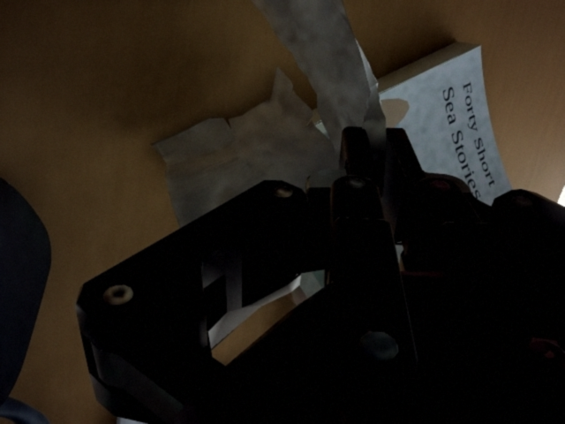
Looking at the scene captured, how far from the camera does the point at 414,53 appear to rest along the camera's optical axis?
1.267 feet

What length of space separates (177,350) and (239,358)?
0.037 feet

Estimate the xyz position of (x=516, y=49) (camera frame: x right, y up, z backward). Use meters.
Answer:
(0.194, 0.135, -0.431)

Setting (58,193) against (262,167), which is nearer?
(262,167)

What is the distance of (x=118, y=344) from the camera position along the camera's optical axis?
8.8 centimetres

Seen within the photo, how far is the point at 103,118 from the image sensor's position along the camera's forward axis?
0.304 metres

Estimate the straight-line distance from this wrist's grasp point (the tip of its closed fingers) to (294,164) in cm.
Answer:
4.3

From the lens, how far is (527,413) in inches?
2.98

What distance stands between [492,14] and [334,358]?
40.0cm

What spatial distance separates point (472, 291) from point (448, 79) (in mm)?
319

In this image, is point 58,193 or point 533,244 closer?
point 533,244

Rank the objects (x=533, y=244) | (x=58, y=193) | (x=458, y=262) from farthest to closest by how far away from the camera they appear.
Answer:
(x=58, y=193) → (x=533, y=244) → (x=458, y=262)

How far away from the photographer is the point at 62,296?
1.088 feet

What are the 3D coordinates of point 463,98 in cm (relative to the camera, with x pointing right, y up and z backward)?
(13.5, 8.5, -39.0)

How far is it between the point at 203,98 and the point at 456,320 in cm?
26.4

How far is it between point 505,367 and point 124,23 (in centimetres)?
27.6

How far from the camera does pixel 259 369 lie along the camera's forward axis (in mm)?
82

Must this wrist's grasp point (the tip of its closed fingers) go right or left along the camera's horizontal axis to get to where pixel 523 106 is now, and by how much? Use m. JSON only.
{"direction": "right", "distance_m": 0.184}

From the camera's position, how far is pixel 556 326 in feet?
0.271

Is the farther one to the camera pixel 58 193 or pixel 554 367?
pixel 58 193

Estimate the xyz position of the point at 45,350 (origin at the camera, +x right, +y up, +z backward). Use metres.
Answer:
(-0.155, -0.090, -0.340)

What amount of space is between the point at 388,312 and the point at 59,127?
0.263 metres

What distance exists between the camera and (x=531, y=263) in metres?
0.133

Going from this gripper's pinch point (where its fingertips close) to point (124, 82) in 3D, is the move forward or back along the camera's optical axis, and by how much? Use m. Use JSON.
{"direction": "forward", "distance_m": 0.129}

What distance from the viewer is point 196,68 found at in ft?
1.042

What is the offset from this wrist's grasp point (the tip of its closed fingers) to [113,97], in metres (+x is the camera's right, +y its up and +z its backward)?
(-0.127, 0.047, -0.129)

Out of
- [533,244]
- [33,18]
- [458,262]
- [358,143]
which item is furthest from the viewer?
[33,18]
